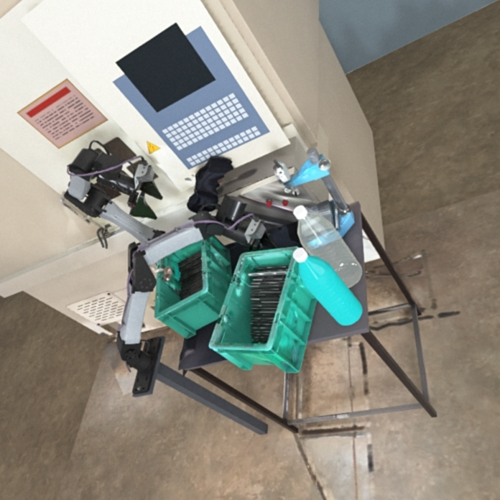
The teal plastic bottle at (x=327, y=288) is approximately 7.7 cm in width.
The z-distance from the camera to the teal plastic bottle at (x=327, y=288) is 106.0 cm.
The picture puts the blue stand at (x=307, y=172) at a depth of 123.4 cm.
